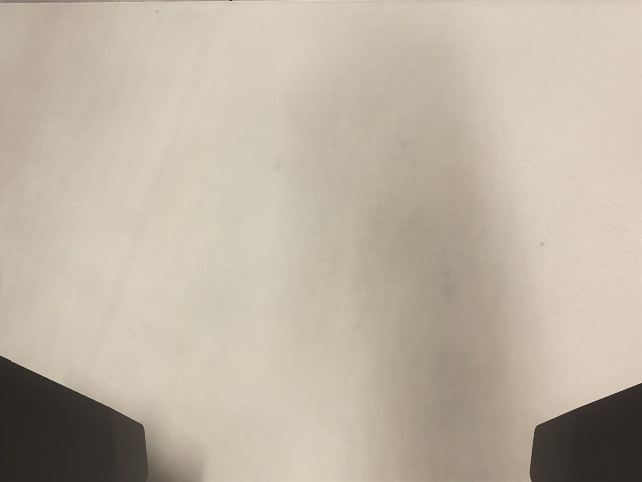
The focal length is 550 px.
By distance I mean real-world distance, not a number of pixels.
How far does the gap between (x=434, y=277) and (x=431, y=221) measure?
1.80 inches

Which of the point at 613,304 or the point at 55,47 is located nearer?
the point at 613,304

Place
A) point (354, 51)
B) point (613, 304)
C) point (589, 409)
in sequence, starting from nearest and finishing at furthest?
1. point (589, 409)
2. point (613, 304)
3. point (354, 51)

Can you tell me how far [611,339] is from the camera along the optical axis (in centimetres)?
34.5

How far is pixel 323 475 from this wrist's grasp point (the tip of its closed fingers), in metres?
0.22

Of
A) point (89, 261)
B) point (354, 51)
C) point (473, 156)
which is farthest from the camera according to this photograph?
point (354, 51)

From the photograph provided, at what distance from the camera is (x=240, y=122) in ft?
1.46

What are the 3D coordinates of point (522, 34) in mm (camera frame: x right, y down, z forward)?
(182, -186, 494)

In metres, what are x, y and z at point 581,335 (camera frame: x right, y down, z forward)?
(0.165, 0.059, 0.346)

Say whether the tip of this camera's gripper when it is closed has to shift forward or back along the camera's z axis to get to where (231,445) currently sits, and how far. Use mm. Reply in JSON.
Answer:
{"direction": "forward", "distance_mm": 210}

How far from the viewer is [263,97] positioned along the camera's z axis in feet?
1.50

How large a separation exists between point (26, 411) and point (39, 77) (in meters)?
0.49

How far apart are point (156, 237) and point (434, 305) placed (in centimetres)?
19.9

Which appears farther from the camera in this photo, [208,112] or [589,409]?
[208,112]

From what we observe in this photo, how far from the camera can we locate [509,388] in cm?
33.0

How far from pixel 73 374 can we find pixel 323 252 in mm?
177

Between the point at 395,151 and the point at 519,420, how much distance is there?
0.21m

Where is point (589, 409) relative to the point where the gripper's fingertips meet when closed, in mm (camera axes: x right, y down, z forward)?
(37, -14, -22)

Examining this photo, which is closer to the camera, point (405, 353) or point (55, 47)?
point (405, 353)

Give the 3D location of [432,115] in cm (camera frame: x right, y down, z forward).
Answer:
(9.0, -10.2, 44.5)

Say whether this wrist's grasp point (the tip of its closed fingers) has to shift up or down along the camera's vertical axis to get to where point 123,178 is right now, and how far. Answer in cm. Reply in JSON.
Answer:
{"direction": "up", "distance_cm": 8.8}

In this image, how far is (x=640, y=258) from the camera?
0.37 meters

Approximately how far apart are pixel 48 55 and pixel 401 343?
0.40 m

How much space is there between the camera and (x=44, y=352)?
34.7 cm

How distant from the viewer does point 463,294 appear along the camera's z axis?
1.188 feet

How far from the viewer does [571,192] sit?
40.3cm

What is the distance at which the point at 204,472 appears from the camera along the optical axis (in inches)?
12.15
